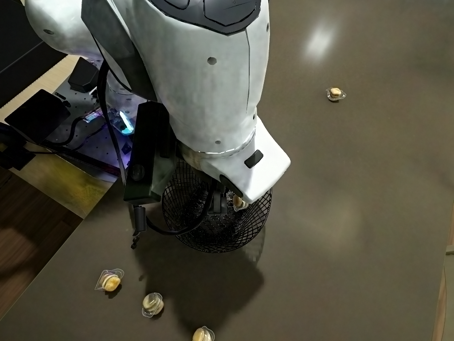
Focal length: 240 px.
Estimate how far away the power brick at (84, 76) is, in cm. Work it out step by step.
True size ≈ 10.3 cm
Edges: (78, 90), (91, 63)
Apparent size = √((91 − 78)² + (90 − 63)²) = 30 px
Distance from the camera = focal length × true size ÷ apparent size = 240 × 10.3 ÷ 30 = 82.4 cm
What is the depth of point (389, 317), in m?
0.427
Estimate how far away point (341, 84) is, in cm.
65.2
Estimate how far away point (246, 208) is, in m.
0.497
